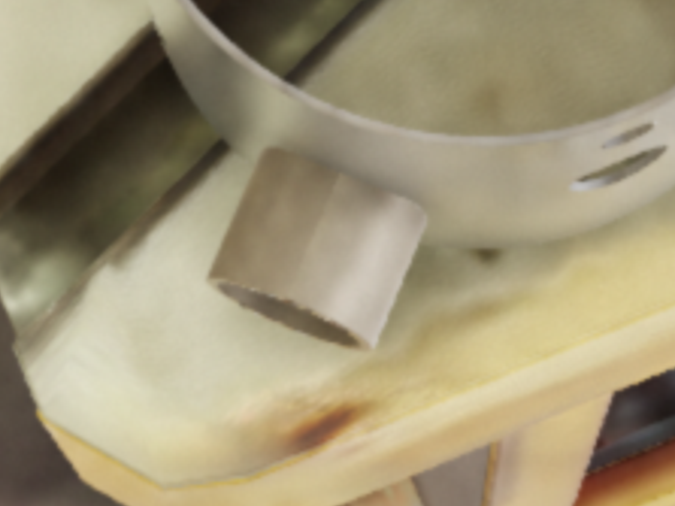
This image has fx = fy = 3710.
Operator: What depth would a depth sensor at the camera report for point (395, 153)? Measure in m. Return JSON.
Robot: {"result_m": 0.498}
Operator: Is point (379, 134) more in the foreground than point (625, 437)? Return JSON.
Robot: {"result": true}
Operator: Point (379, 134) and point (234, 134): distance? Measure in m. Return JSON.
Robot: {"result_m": 0.062}
